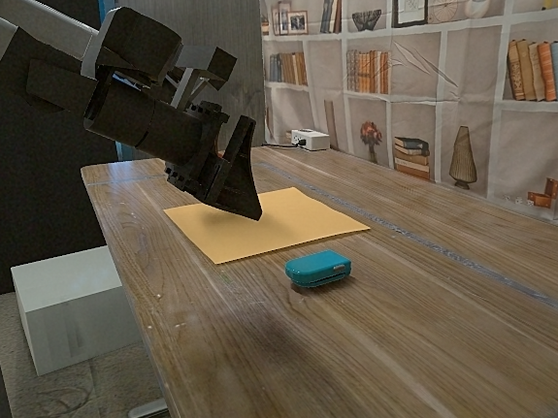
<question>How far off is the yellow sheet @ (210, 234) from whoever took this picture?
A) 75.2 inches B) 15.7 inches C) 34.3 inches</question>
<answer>C</answer>
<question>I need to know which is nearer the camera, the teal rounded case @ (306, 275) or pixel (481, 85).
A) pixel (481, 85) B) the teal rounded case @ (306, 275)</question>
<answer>B</answer>
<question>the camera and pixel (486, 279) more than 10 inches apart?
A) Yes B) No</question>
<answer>A</answer>
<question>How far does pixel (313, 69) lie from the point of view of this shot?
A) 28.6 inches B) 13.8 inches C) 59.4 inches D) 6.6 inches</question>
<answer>C</answer>
